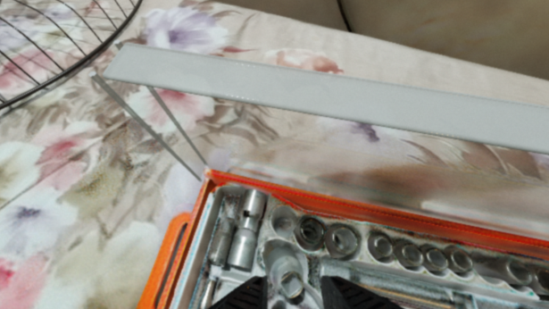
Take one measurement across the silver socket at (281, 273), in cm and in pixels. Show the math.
True span: about 1.7 cm
Edges: (269, 278), (302, 267)
Apparent span = sqrt((302 - 269)^2 + (278 - 267)^2) = 35 px
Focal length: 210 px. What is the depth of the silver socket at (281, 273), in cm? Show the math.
Distance from the camera = focal length * true span / apparent span = 210 * 1.7 / 35 = 10.2 cm
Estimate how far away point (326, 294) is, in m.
0.071
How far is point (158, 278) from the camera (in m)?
0.118
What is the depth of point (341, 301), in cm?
5.8
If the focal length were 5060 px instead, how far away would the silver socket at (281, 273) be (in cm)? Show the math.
Distance from the camera = focal length * true span / apparent span = 5060 * 1.7 / 35 = 245.8 cm
